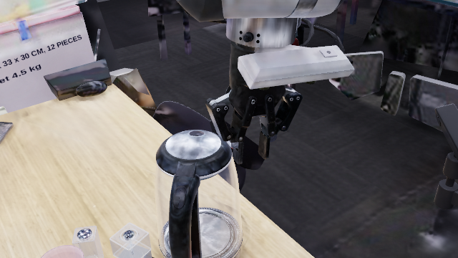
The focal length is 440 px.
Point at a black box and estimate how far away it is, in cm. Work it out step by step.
Position in the image: (65, 81)
Edge pixels: (50, 88), (109, 71)
Size in the image = sqrt((109 - 50)^2 + (88 - 71)^2) = 61 px
Real size ≈ 19.9 cm
Distance from the camera = focal length * real size / size in the image = 440 * 19.9 / 61 = 143.5 cm
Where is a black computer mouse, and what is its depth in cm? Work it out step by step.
Position in the image: (98, 89)
Edge pixels: (76, 93), (107, 85)
Size in the image = sqrt((107 - 76)^2 + (93 - 85)^2) = 32 px
Real size ≈ 10.0 cm
Distance from the camera = focal length * real size / size in the image = 440 * 10.0 / 32 = 137.5 cm
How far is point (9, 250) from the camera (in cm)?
85.6
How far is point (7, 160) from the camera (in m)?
1.12
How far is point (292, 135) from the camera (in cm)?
256.7
